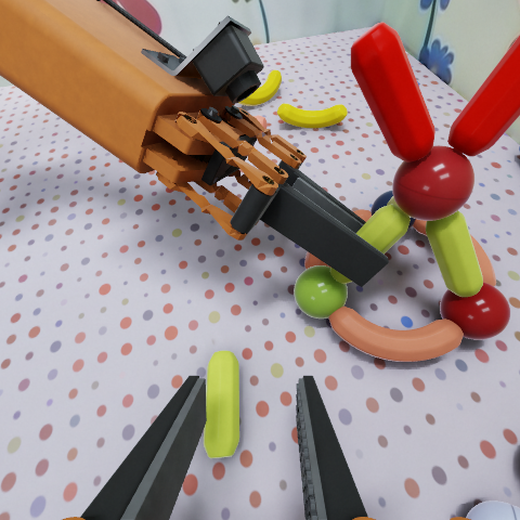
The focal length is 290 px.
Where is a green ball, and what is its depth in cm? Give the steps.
Pixel: (321, 287)
Opposite edges: (300, 274), (336, 309)
Size in pixels = √((336 - 300)² + (309 - 274)²) = 50 px
Physical size ≈ 3.1 cm
Distance = focal length × physical size / size in pixels = 290 × 3.1 / 50 = 18.0 cm
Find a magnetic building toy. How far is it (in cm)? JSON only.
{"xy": [450, 180], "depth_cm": 12.2}
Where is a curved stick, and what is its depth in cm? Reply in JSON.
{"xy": [423, 346], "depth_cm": 16.1}
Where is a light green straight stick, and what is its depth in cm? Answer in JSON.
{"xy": [220, 373], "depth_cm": 16.2}
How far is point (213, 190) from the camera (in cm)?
14.9
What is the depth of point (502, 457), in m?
0.150
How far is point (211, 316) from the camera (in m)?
0.202
